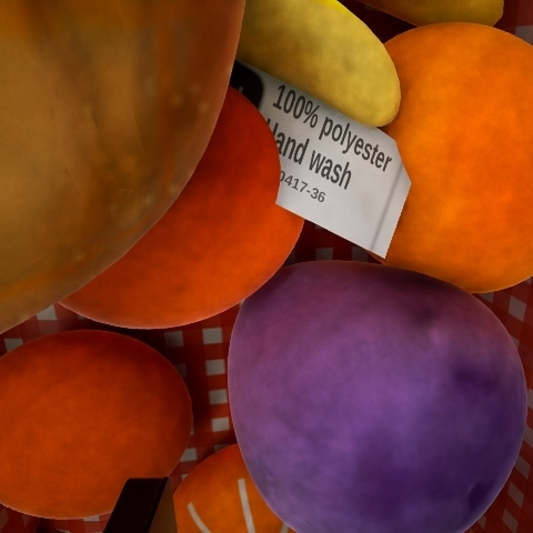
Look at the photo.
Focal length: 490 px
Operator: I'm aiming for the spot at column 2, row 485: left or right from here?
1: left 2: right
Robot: 1
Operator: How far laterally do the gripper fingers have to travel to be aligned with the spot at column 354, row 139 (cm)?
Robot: 0.5 centimeters left.
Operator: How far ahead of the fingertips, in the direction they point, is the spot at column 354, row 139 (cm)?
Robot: 0.9 centimeters.
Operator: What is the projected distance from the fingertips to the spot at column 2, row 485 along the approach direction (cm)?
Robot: 0.9 centimeters.
